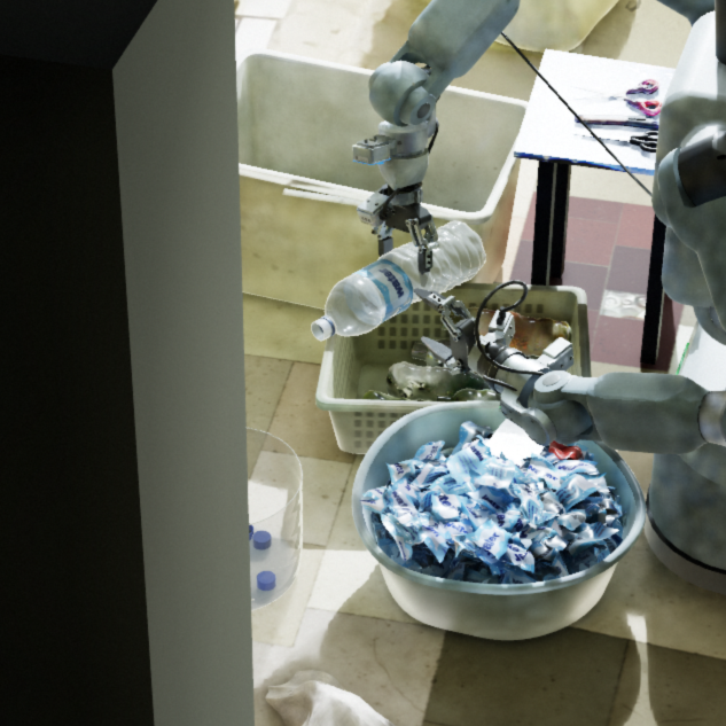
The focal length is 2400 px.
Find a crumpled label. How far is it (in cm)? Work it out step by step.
Location: (454, 505)
Opposite edges: (434, 517), (511, 503)
Span in pixels = sqrt((511 - 434)^2 + (517 - 503)^2) = 78 px
Actual span: about 12.2 cm
Depth = focal length * actual span / span in pixels = 2400 * 12.2 / 78 = 375.4 cm
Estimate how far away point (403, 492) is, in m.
3.597
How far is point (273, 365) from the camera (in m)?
4.095
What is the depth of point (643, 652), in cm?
355.7
